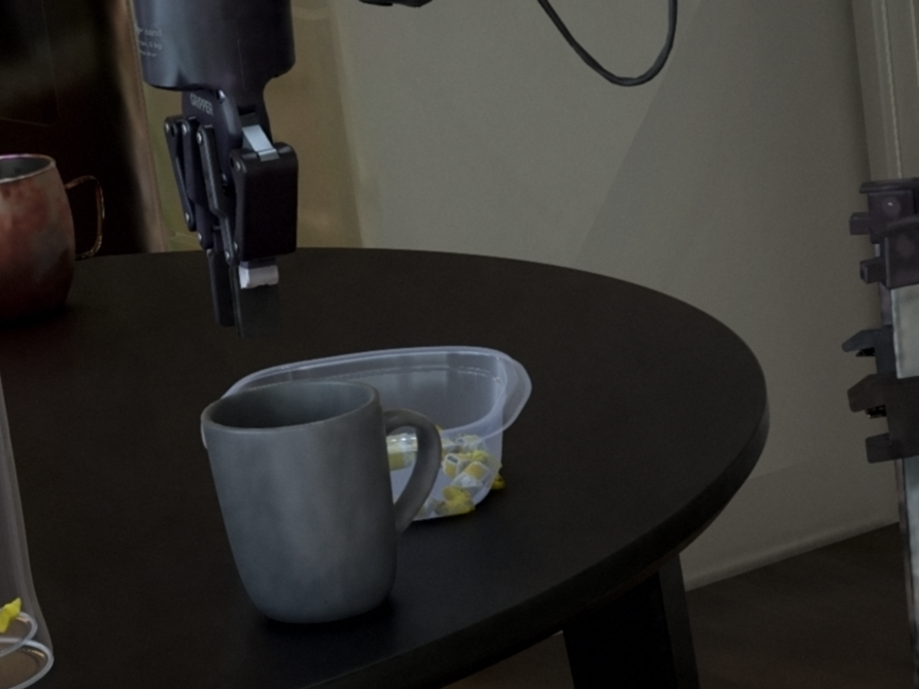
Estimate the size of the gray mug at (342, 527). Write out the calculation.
Real span ≈ 12.6 cm
Edge pixels: (309, 379), (361, 613)
Span in pixels = √((361 - 309)² + (613 - 379)²) = 240 px
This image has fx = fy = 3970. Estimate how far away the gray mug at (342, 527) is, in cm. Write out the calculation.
Distance = focal length · real span / span in pixels = 3970 · 12.6 / 240 = 208.4 cm
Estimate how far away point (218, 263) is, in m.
1.942
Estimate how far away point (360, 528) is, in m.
1.938
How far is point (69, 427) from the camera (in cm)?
237.6
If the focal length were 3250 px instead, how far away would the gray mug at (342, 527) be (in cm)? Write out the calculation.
Distance = focal length · real span / span in pixels = 3250 · 12.6 / 240 = 170.6 cm
